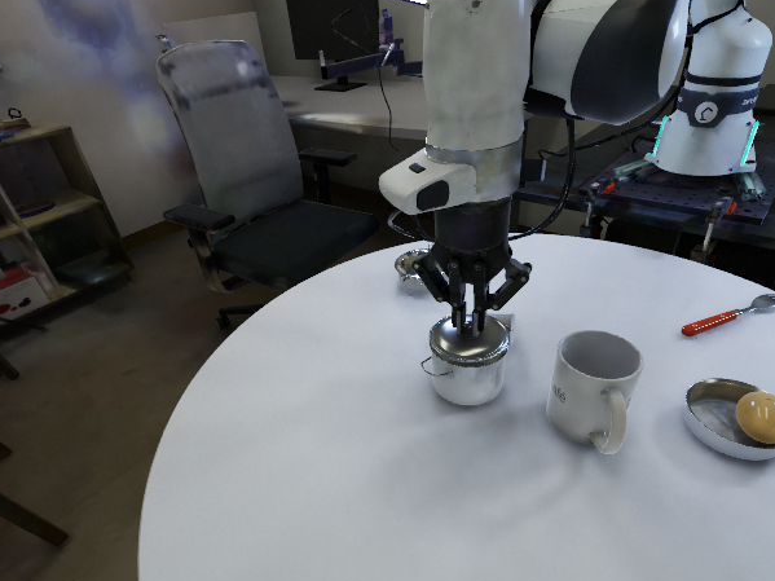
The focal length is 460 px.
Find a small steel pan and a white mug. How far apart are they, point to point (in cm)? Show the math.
Small steel pan: at (725, 428), depth ≈ 50.0 cm
White mug: at (598, 394), depth ≈ 45.6 cm
Offset across the image ≈ 16.7 cm
Depth offset = 50.0 - 45.6 = 4.4 cm
Total distance = √(offset across the image² + depth offset²) = √(16.7² + 4.4²) = 17.3 cm
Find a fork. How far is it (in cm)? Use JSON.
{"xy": [757, 304], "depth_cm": 65.3}
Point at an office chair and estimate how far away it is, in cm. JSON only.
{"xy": [227, 86], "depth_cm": 145.0}
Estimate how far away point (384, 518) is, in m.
0.46
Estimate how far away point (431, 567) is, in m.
0.41
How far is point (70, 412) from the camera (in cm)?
168.2
